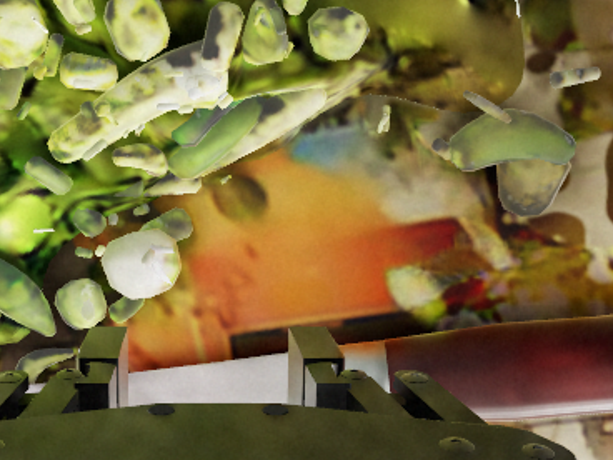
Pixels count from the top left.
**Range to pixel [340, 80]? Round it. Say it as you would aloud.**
thirty centimetres

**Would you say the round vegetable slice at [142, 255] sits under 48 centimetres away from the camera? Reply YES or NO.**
YES

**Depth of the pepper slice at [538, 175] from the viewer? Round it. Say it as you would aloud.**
thirty-two centimetres

